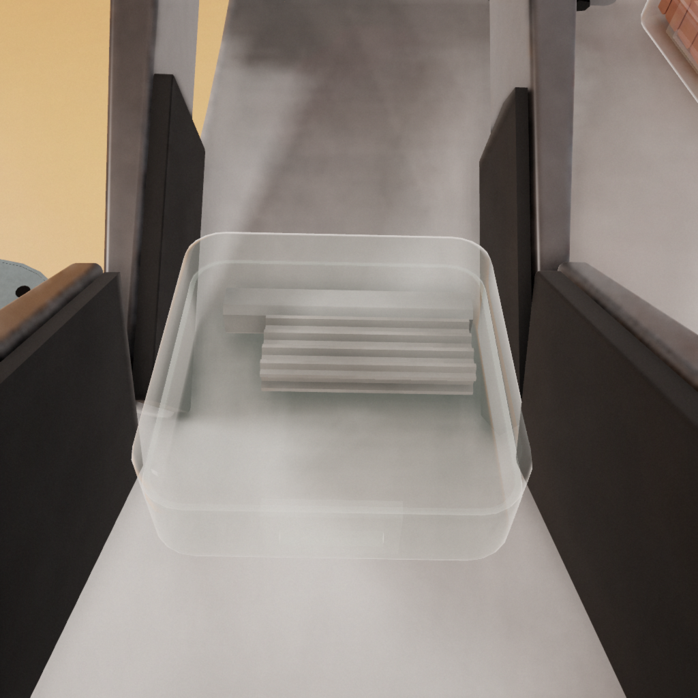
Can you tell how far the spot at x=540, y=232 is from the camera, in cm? 10.6 cm
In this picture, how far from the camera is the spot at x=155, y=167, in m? 0.108 m
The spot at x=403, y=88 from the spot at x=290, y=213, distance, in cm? 4.8 cm
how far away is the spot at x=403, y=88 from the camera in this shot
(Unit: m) 0.175 m
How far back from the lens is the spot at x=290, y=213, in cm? 15.5 cm
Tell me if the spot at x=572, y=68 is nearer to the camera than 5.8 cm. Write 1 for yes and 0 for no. 0
